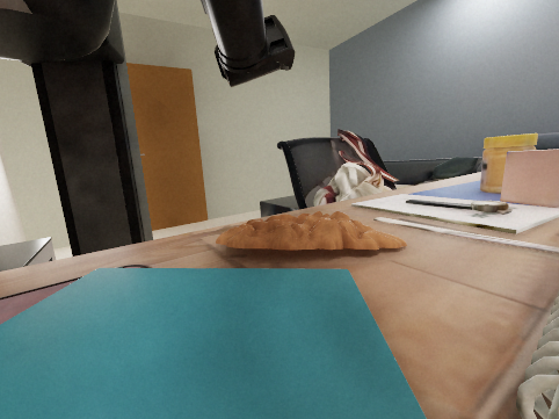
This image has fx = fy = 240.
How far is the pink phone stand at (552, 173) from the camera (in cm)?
30.6
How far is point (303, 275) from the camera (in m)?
0.180
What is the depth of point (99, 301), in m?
0.168
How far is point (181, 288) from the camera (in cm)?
17.6
